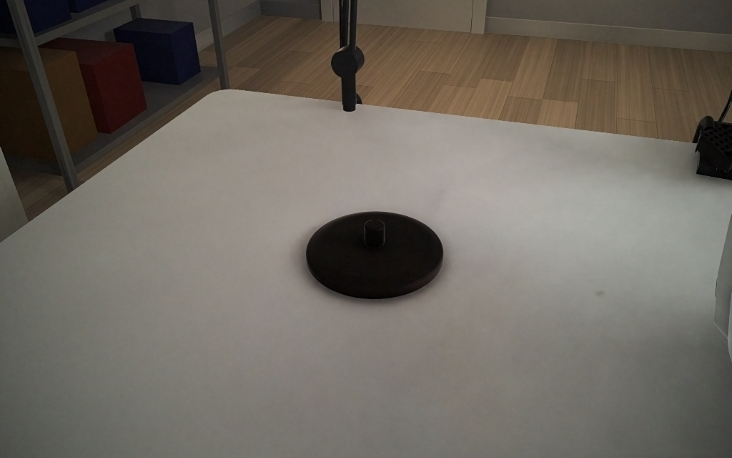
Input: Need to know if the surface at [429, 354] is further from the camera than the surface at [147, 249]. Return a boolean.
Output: False
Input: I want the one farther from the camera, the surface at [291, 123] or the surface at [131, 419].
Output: The surface at [291, 123].
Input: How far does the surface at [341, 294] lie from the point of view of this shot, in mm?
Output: 524 millimeters.
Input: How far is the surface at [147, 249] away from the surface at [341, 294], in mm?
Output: 192 millimeters.
